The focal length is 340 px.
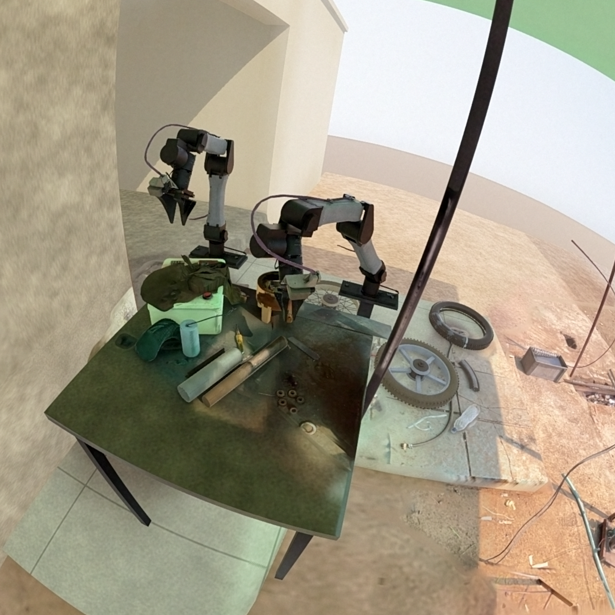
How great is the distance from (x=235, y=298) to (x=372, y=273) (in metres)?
0.465

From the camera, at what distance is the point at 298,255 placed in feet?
2.503

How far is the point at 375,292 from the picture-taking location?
120.6cm

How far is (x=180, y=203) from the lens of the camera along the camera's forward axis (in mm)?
853

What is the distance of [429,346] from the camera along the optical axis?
2307 millimetres

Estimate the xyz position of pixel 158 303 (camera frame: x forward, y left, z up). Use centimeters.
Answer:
(87.0, 41.3, 0.9)

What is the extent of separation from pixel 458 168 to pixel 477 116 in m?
0.135

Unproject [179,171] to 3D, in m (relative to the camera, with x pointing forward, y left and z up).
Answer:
(0.833, 0.353, 0.378)

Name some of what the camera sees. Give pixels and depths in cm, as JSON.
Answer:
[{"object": "dark metal pole", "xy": [505, 3], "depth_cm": 42.2}, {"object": "brown wooden handle", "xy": [274, 350], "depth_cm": 90.7}, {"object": "motorcycle wheel", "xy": [418, 398], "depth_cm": 189.2}, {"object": "grey pipe", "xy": [218, 365], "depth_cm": 80.5}, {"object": "dark rag", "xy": [162, 280], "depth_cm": 92.9}]

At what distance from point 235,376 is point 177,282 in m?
0.345

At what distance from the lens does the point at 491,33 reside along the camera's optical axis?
485mm

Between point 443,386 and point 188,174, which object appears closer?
point 188,174

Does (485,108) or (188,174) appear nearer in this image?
(485,108)

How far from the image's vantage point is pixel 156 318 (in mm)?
893

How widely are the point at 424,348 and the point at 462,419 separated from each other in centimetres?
64.6

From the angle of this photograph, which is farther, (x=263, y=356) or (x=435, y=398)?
(x=435, y=398)

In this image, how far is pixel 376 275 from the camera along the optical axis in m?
1.128

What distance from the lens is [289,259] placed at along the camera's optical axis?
2.445ft
